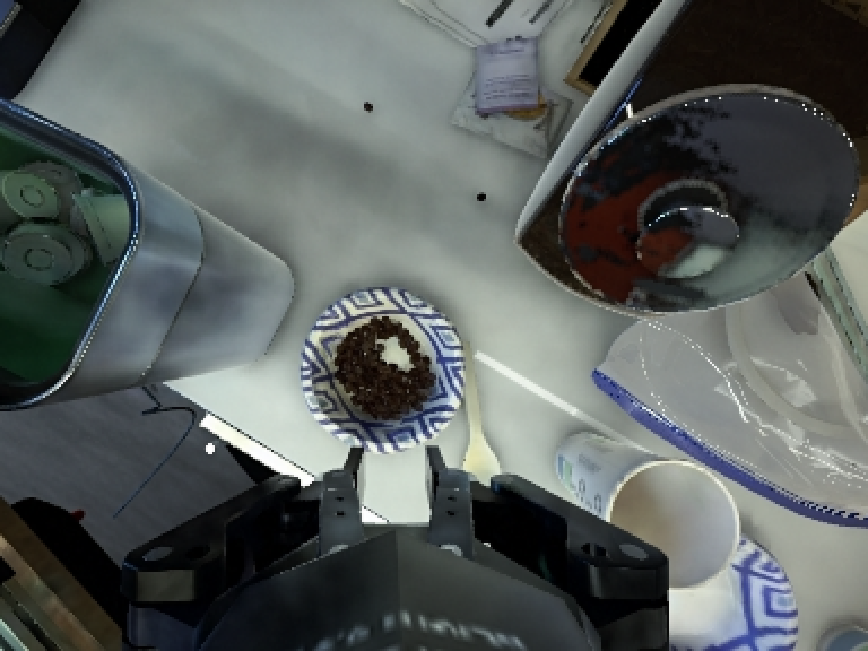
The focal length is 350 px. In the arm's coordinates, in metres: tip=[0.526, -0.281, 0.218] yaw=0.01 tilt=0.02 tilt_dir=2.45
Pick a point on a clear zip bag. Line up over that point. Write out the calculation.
Clear zip bag: at (692, 376)
Spot straight below the gripper: (398, 402)
Gap right in the image ≈ 0.251 m
Gap up in the image ≈ 0.033 m
Image right, in the arm's axes = (cos(yaw), sin(yaw)) = (cos(0.01), sin(0.01)) = (1.000, 0.010)
Image up, in the arm's axes = (-sin(yaw), cos(yaw)) = (-0.010, 1.000)
Move = gap right · image right + gap up · image up = 0.251 · (1.000, 0.010) + 0.033 · (-0.010, 1.000) = (0.251, 0.036) m
New position = tip + move = (0.526, -0.281) + (0.251, 0.036) = (0.777, -0.245) m
Distance to move = √(0.251² + 0.036²) = 0.254 m
Lined up before the move (within 0.02 m)? 0.254 ≥ 0.02, so no
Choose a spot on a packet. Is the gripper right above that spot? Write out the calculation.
Packet: at (541, 125)
Spot straight below the gripper: (398, 402)
Gap right in the image ≈ 0.144 m
Gap up in the image ≈ 0.282 m
Image right, in the arm's axes = (cos(yaw), sin(yaw)) = (cos(0.01), sin(0.01)) = (1.000, 0.010)
Image up, in the arm's axes = (-sin(yaw), cos(yaw)) = (-0.010, 1.000)
Move = gap right · image right + gap up · image up = 0.144 · (1.000, 0.010) + 0.282 · (-0.010, 1.000) = (0.141, 0.283) m
New position = tip + move = (0.526, -0.281) + (0.141, 0.283) = (0.667, 0.002) m
Distance to move = √(0.141² + 0.283²) = 0.316 m
Lined up (within 0.02 m)? 0.316 ≥ 0.02, so no
